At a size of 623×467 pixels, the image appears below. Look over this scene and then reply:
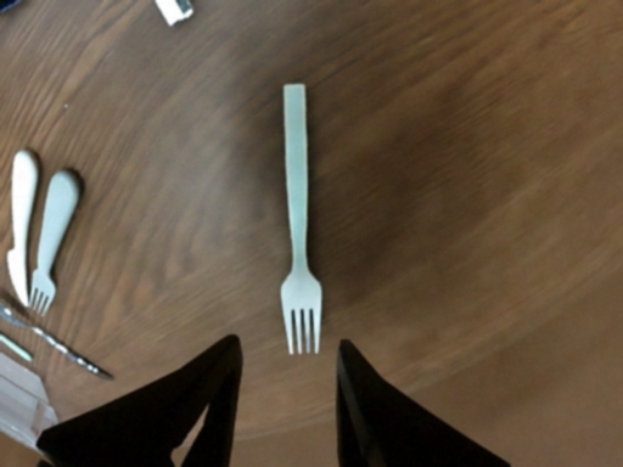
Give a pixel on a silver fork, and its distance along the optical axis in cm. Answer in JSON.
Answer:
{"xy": [9, 315], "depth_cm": 18.2}

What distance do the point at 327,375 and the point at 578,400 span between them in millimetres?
260

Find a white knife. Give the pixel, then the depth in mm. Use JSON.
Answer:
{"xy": [23, 161], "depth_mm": 116}

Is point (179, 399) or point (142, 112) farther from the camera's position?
point (142, 112)

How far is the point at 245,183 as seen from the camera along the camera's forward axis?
14.8cm

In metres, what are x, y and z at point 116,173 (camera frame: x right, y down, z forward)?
(-0.106, -0.033, 0.138)

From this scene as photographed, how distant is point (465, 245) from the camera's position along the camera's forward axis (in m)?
0.18

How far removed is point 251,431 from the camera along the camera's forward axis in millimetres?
356

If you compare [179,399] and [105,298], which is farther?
[105,298]

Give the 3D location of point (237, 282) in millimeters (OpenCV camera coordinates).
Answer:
(-47, 31, 186)

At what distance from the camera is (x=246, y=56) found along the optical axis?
0.11 meters

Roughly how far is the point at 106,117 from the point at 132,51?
36 mm

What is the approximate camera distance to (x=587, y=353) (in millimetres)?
201

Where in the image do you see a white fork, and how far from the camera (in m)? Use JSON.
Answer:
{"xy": [298, 291], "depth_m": 0.192}

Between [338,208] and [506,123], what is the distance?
0.11m

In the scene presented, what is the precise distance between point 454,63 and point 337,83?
0.191 feet

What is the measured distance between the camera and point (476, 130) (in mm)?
136

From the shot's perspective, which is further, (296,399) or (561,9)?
(296,399)

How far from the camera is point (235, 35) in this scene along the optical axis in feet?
0.35

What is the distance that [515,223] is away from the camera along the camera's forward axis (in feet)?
0.57
